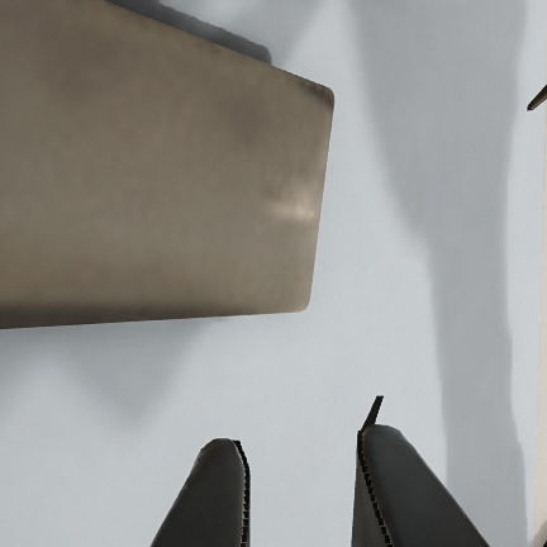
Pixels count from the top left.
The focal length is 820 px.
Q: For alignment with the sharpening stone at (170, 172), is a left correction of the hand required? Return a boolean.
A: True
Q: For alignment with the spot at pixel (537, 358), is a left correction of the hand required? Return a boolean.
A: False
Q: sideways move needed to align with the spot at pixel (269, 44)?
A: From here, 0.4 cm to the left.
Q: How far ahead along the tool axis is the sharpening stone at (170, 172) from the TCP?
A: 7.2 cm in the pointing direction.
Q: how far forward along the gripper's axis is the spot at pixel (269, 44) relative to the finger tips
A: That'd be 13.1 cm.
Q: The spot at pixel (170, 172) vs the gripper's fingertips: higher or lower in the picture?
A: In the picture, the spot at pixel (170, 172) appears higher than the gripper's fingertips.
